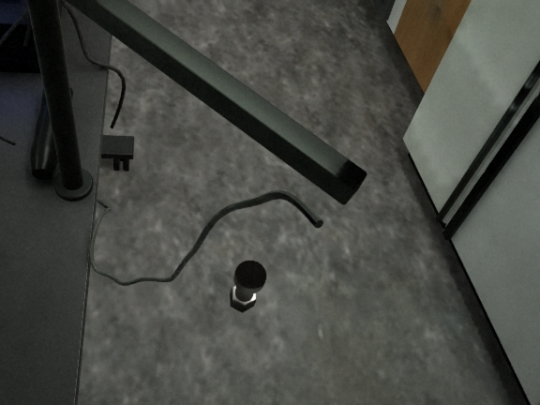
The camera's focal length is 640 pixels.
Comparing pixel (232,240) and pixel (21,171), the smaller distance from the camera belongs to pixel (21,171).
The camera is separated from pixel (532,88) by 1.4 metres.
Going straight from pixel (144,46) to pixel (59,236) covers 0.4 metres.
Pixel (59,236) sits 0.8 metres from the camera.
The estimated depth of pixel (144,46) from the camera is 0.5 metres.
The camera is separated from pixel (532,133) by 1.4 metres.
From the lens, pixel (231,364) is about 1.6 metres away.
